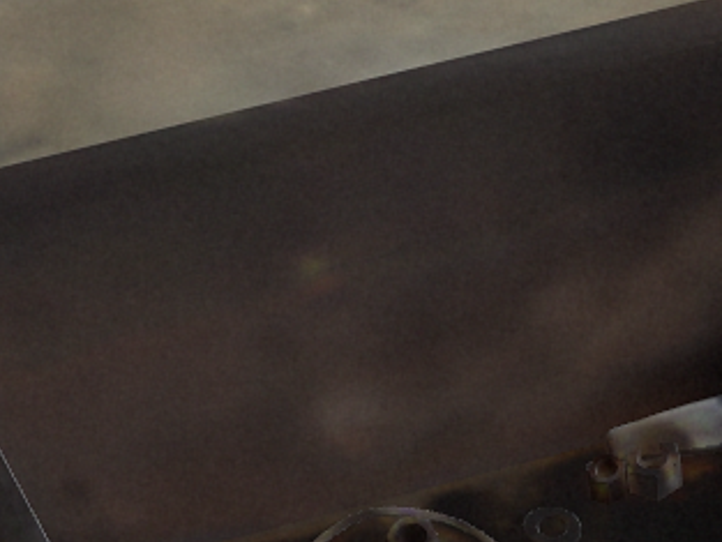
measured depth of the spot at (x=397, y=174) ... 0.62 m
camera-to-spot at (x=499, y=157) distance ... 0.62 m
the spot at (x=545, y=485) depth estimate ... 0.67 m
lens-to-spot at (x=688, y=413) distance ... 0.66 m
distance from camera to the spot at (x=665, y=485) ... 0.66 m
direct distance the spot at (x=397, y=174)–the spot at (x=337, y=443) ... 0.06 m
the spot at (x=107, y=220) distance to camera ... 0.60 m
